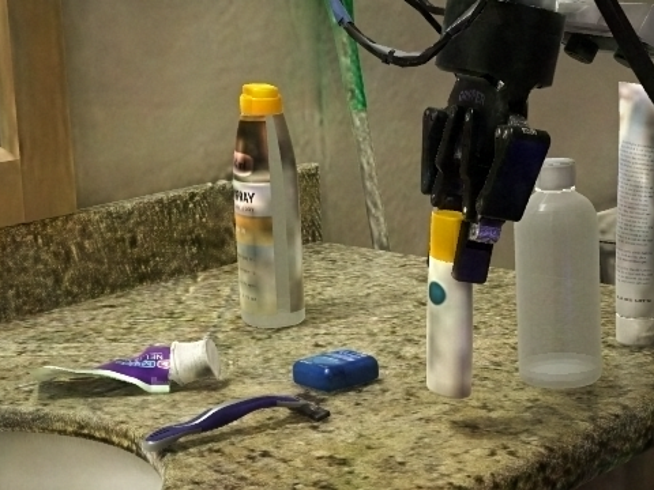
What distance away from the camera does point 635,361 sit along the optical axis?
1.15m

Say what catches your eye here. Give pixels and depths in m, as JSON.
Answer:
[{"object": "purple razor", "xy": [166, 434], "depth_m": 0.994}, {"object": "small bottle", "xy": [450, 324], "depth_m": 0.984}, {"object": "blue dental floss box", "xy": [350, 365], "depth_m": 1.111}, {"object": "spray bottle", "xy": [263, 158], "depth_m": 1.256}, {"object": "translucent bottle", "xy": [552, 282], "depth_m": 1.074}]

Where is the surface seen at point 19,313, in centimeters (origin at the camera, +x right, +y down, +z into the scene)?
(-26.2, 5.9, 135.1)

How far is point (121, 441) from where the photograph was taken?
105.3 centimetres

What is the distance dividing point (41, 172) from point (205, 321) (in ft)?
0.63

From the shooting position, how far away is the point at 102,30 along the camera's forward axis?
1.41m

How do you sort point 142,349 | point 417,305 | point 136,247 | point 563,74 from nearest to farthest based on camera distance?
point 142,349, point 417,305, point 136,247, point 563,74

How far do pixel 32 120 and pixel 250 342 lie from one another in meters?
0.28

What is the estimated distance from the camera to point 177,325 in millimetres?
1306

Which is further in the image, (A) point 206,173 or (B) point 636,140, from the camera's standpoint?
(A) point 206,173

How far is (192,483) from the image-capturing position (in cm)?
93.7

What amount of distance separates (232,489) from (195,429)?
3.46 inches

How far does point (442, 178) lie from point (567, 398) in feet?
0.61

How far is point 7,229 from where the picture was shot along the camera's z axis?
133.2 cm

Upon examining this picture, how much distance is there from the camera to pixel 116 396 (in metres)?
1.12

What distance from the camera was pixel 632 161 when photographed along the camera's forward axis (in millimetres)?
1168

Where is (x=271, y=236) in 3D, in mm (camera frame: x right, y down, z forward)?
(-44, -7, 1267)

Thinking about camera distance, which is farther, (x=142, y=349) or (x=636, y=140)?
(x=142, y=349)
